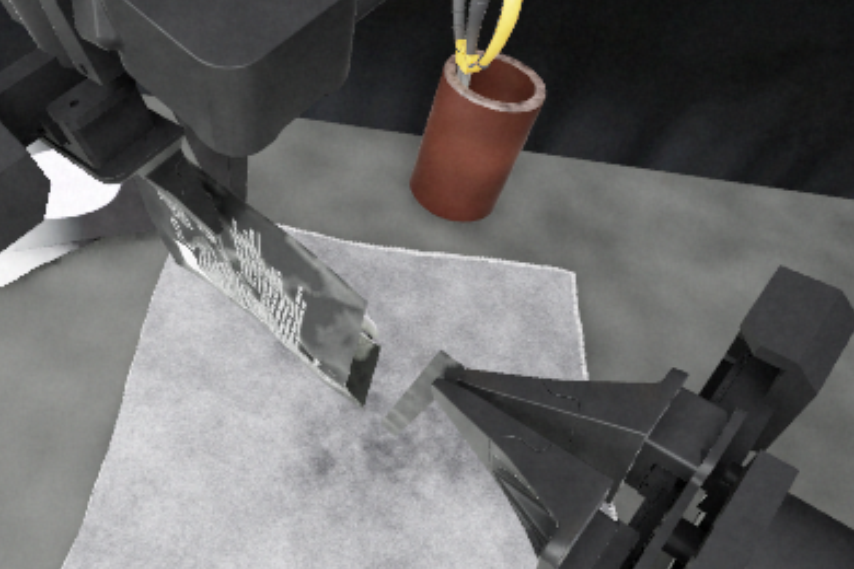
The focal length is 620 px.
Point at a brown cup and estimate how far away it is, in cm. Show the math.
Location: (493, 134)
Edge pixels: (427, 121), (521, 152)
Size in the image = sqrt((521 - 427)^2 + (152 - 121)^2) = 99 px
Real size: about 7.9 cm
Distance = focal length * real size / size in the image = 620 * 7.9 / 99 = 49.5 cm
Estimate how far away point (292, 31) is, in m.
0.13
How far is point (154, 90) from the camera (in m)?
0.15
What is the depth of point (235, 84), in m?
0.13
